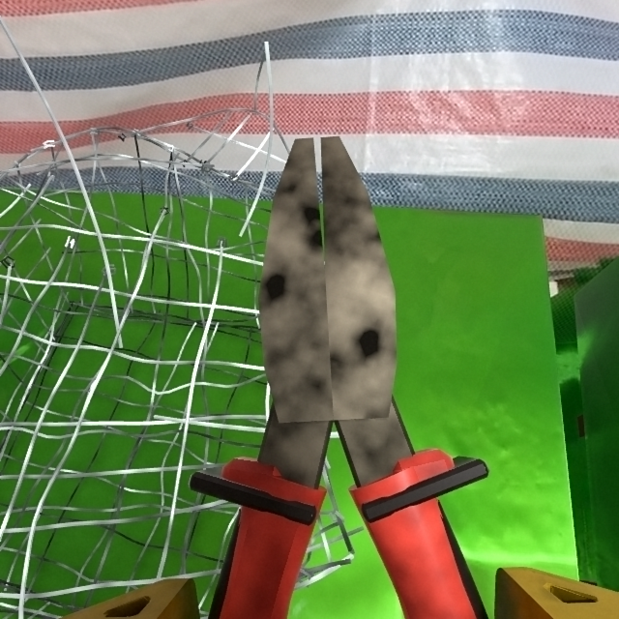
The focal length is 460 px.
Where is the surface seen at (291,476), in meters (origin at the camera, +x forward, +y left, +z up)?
(0.082, 0.003, -0.030)

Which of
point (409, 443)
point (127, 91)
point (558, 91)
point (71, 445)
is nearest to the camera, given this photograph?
point (409, 443)

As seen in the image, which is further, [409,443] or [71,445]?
[71,445]

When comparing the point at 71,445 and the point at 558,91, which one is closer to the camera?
the point at 71,445

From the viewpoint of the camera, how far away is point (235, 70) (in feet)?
2.248

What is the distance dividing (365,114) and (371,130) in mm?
26

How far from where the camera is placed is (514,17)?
62.6 centimetres

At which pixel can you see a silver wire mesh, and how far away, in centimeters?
(196, 508), 22.0 centimeters

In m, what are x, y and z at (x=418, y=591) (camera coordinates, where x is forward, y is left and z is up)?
(0.074, -0.018, -0.046)

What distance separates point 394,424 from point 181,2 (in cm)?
67.5

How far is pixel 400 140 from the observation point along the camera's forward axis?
0.684 meters

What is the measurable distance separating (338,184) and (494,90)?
66.9 centimetres

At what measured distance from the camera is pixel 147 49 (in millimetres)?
635

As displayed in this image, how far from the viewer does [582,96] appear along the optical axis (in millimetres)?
645

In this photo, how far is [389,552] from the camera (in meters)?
0.077

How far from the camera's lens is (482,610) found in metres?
0.075

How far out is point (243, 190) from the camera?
0.815m

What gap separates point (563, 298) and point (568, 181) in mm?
192
